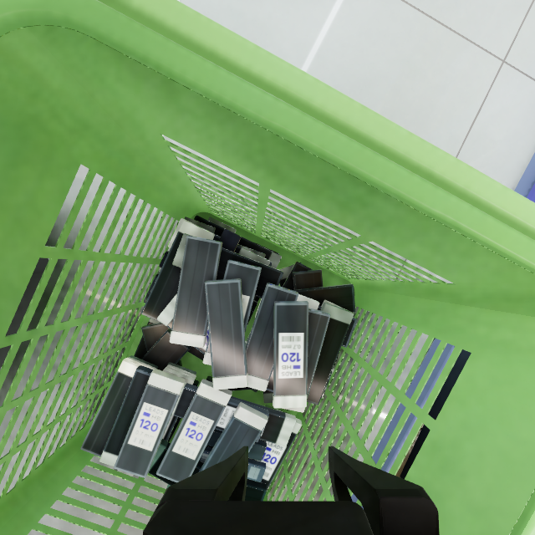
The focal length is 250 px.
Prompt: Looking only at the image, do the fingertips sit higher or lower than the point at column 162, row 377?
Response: In the image, the fingertips appear lower than the point at column 162, row 377.

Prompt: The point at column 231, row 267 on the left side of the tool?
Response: yep

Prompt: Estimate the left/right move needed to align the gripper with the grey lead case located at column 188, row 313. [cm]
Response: Probably 8.9 cm left.

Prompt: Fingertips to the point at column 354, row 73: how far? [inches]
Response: 14.8 in in a straight line.

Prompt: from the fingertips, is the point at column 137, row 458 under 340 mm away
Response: yep

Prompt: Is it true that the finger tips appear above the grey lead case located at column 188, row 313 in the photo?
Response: Nope.

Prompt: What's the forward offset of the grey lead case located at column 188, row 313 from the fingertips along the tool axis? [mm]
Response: Approx. 69 mm.

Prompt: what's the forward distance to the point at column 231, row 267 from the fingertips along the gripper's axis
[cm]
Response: Close to 6.6 cm.

